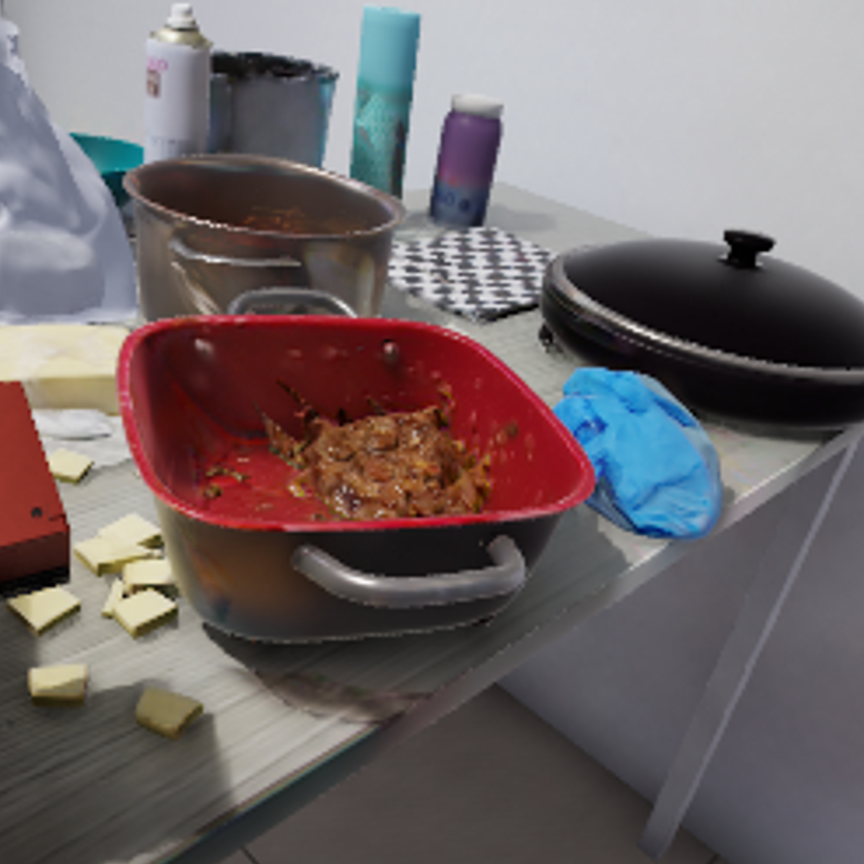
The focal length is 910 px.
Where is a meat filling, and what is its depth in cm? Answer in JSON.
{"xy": [463, 498], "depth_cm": 58.9}
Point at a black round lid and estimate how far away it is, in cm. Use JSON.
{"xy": [785, 306], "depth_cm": 82.4}
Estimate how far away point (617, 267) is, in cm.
88.7
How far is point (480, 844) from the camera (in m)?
1.532
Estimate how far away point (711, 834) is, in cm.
158.0
